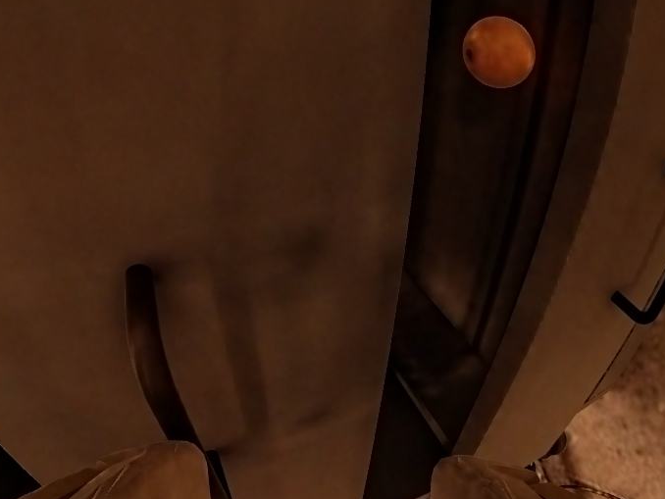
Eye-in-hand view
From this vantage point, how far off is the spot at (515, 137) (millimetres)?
roughly 325 millimetres
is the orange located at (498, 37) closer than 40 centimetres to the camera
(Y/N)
Y
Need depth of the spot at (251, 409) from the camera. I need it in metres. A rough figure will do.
roughly 0.14 metres
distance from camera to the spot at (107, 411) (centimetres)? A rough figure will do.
roughly 11 centimetres
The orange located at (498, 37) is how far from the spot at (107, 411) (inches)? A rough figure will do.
roughly 12 inches
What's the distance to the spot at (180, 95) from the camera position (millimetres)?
roughly 77 millimetres
